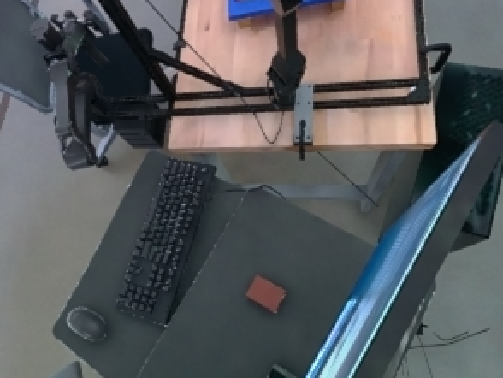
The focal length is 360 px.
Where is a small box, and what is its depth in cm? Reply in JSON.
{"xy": [264, 293], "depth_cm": 76.3}
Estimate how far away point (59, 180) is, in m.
2.214
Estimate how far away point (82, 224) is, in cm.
208.2
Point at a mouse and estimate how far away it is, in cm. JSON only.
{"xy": [96, 330], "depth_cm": 91.5}
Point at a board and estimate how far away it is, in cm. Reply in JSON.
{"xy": [243, 9], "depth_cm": 109.7}
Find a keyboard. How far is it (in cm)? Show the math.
Location: (163, 223)
Edges: (140, 318), (192, 161)
Size in pixels = √((192 - 140)² + (318 - 161)²) = 165 px
Physical size ≈ 44.0 cm
Distance = focal length × physical size / size in pixels = 360 × 44.0 / 165 = 96.0 cm
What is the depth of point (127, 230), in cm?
102.1
